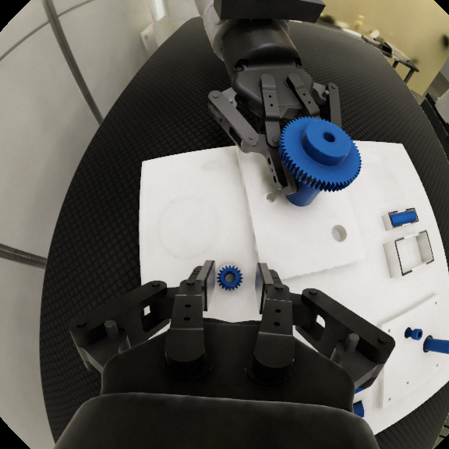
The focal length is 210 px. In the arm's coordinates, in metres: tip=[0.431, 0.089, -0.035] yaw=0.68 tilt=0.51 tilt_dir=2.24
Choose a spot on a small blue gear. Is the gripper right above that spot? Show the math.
Small blue gear: pixel (235, 272)
Going straight down, the gripper lands at: (235, 278)
Gap right in the picture ≈ 0.000 m
Gap up in the picture ≈ 0.005 m
Picture right, in the arm's axes = (cos(yaw), sin(yaw)) = (cos(0.68), sin(0.68)) = (0.778, 0.629)
Picture up, in the arm's axes = (-sin(yaw), cos(yaw)) = (-0.629, 0.778)
Move = gap right × picture right + gap up × picture up = 0.000 × (0.778, 0.629) + 0.005 × (-0.629, 0.778) = (-0.003, 0.004) m
Target = tip + move = (0.431, 0.089) + (-0.003, 0.004) = (0.428, 0.093) m
Length of the move = √((-0.003)² + 0.004²) = 0.005 m
Lined up (within 0.02 m)? 0.005 < 0.02, so yes
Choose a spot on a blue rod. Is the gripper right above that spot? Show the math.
Blue rod: pixel (394, 218)
Going straight down, the gripper lands at: (235, 278)
Gap right in the picture ≈ 0.176 m
Gap up in the picture ≈ 0.063 m
Picture right, in the arm's axes = (cos(yaw), sin(yaw)) = (cos(0.68), sin(0.68)) = (0.778, 0.629)
Picture up, in the arm's axes = (-sin(yaw), cos(yaw)) = (-0.629, 0.778)
Move = gap right × picture right + gap up × picture up = 0.176 × (0.778, 0.629) + 0.063 × (-0.629, 0.778) = (0.097, 0.160) m
Target = tip + move = (0.431, 0.089) + (0.097, 0.160) = (0.528, 0.249) m
Length of the move = √(0.097² + 0.160²) = 0.187 m
Lined up (within 0.02 m)? 0.187 ≥ 0.02, so no
